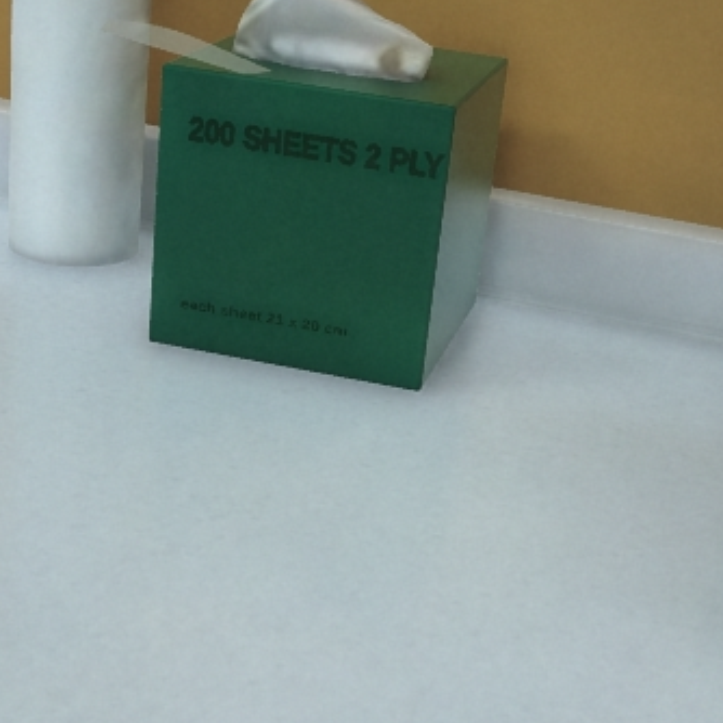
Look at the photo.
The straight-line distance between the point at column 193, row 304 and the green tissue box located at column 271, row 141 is 3.0 in.
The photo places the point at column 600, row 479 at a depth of 21.1 in.
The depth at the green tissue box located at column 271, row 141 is 22.5 in.
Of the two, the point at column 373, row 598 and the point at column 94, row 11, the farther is the point at column 94, row 11.
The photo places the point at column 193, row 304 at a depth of 23.9 in.
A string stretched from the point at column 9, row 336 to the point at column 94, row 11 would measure 5.8 in.
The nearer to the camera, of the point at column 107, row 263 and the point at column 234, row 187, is the point at column 234, row 187.
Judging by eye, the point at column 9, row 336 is 24.0 in from the camera.
